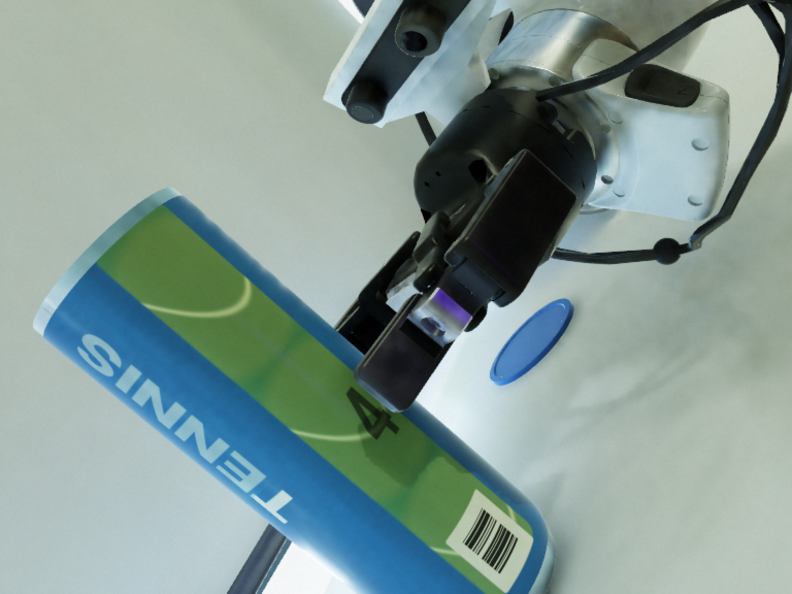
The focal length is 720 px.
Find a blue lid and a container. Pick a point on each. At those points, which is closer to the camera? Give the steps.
Blue lid: pixel (558, 317), depth ~ 48.0 cm
Container: pixel (193, 322), depth ~ 24.3 cm
Compare the depths: 24.3 < 48.0
Closer to the camera: container
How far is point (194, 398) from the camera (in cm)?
24.5
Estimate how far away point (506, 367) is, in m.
0.490
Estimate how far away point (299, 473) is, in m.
0.249
